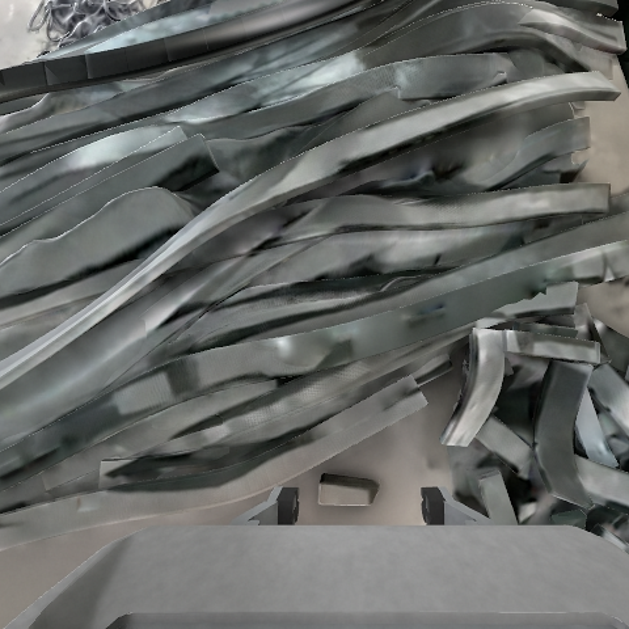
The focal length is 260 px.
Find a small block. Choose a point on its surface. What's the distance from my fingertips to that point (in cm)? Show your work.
Where the fingertips would meet: pixel (360, 497), depth ≈ 16.0 cm
Small block: pixel (347, 492), depth ≈ 24.9 cm
Ahead = object depth - fingertip depth = 24.9 - 16.0 = 8.9 cm
Right of the fingertips ≈ -1.0 cm
Down from the fingertips ≈ 5.7 cm
Straight-line distance = sqrt(ahead^2 + right^2 + down^2) = sqrt(8.9^2 + (-1.0)^2 + 5.7^2) = 10.6 cm
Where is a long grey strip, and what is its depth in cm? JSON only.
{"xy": [11, 469], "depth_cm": 21.6}
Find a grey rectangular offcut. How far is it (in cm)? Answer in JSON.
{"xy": [554, 347], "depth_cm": 21.9}
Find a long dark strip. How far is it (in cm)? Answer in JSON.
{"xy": [261, 22], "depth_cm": 22.9}
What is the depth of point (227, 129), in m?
0.23
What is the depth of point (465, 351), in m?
0.27
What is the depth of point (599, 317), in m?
0.27
